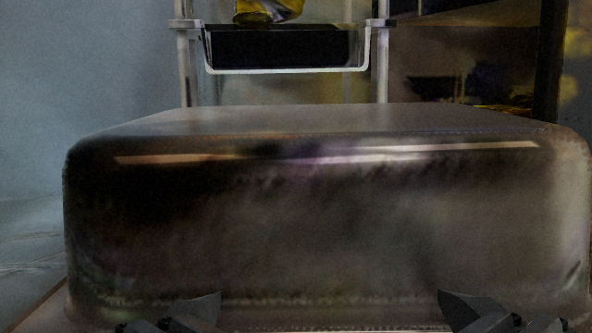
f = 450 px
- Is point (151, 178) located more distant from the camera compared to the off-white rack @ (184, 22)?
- no
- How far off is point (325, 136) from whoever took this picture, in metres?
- roughly 0.223 metres
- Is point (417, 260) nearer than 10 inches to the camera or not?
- yes
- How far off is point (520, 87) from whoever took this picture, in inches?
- roughly 41.7 inches
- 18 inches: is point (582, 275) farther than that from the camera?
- no
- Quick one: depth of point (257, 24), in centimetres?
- roughly 65.5 centimetres
